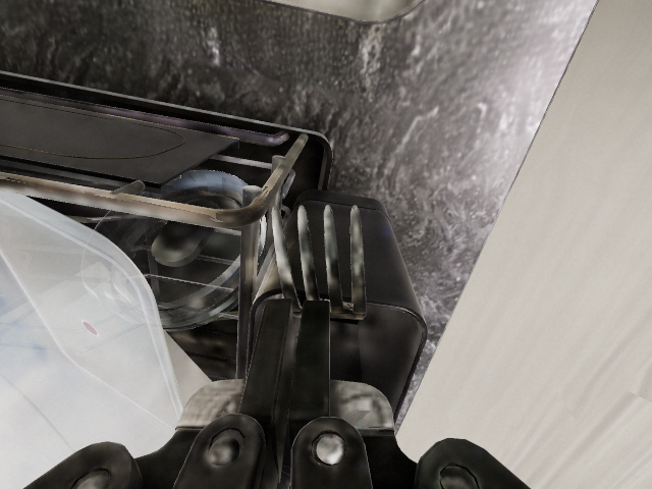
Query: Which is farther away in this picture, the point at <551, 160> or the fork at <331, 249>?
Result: The point at <551, 160>
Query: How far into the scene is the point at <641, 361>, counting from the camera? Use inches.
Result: 54 in
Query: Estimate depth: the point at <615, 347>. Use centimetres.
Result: 136 cm
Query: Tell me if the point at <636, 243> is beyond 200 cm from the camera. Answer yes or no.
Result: No
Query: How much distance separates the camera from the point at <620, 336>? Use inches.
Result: 52 in
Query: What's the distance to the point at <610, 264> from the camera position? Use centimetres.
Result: 120 cm
